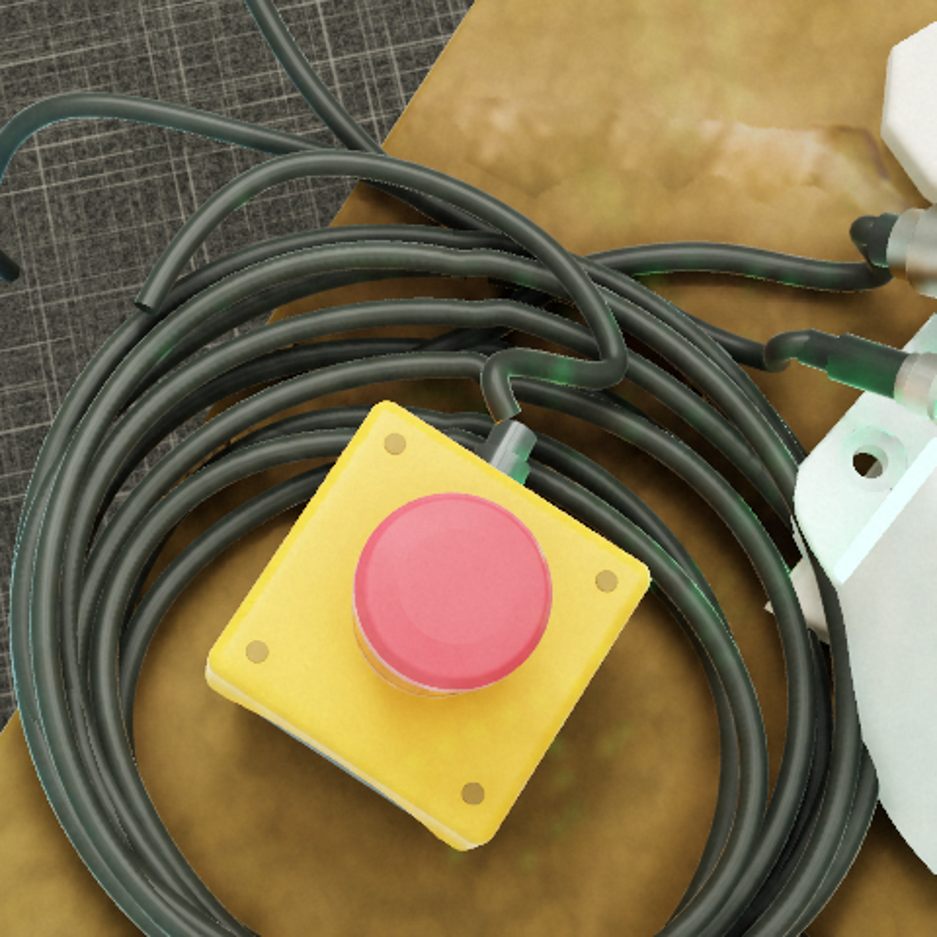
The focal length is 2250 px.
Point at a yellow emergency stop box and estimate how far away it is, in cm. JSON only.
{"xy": [430, 676], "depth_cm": 46.2}
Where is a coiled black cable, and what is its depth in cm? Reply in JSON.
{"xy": [795, 867], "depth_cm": 52.5}
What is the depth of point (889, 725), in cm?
51.9
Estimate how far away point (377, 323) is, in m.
0.568
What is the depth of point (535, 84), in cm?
60.2
